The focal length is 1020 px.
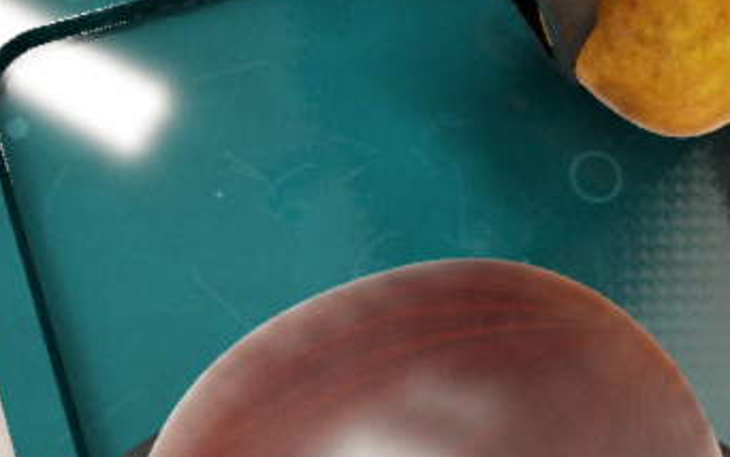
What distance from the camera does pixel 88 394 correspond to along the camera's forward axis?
0.21 metres

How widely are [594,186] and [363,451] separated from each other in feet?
0.52

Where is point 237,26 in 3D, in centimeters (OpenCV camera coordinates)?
(-2.9, -4.7, 23.6)

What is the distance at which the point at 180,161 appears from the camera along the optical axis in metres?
0.23

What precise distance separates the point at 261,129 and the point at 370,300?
13.6cm

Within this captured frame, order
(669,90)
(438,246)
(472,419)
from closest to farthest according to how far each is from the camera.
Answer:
(472,419)
(669,90)
(438,246)

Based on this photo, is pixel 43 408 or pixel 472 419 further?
pixel 43 408

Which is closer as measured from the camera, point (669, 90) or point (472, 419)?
point (472, 419)

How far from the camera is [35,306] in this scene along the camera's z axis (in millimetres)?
212

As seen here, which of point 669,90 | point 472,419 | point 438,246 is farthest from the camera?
point 438,246

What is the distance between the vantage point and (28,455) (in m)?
0.20

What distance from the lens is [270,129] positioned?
0.23 meters

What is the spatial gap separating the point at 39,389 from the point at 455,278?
13.2cm

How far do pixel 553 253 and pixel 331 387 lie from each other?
145mm

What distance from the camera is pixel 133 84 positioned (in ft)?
0.76

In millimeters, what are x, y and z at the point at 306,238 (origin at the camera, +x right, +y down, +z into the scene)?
(-13, 2, 225)

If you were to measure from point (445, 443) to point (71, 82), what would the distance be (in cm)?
17.0

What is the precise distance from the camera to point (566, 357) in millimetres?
94

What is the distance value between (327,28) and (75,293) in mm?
82

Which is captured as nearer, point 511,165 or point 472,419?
point 472,419

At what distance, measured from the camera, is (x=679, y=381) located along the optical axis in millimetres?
104

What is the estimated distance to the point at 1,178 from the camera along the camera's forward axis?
0.22m

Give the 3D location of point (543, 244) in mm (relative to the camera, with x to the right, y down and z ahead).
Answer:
(40, 4, 228)
